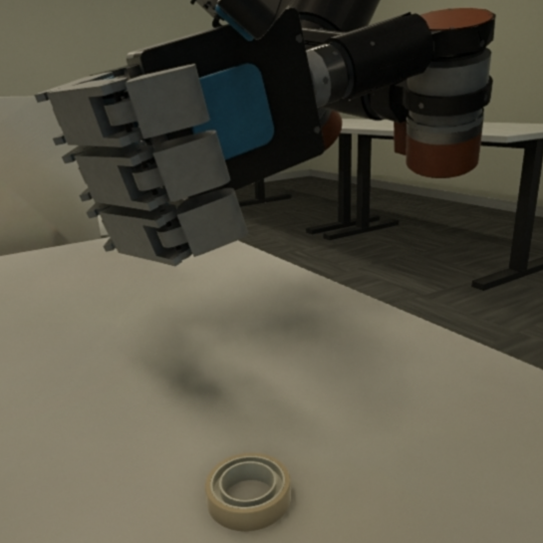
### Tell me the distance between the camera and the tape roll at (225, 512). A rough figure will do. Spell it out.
Twenty-three centimetres.

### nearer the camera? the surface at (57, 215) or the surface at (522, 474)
The surface at (522, 474).

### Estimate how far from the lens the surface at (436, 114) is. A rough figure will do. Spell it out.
Forty-four centimetres.

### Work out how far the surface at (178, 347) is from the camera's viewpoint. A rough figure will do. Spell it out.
Forty-one centimetres.

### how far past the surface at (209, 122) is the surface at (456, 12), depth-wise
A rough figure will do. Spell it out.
Ten centimetres.

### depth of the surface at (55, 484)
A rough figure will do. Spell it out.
Twenty-six centimetres.

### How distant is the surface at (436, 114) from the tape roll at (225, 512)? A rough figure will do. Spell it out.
Thirty-six centimetres.

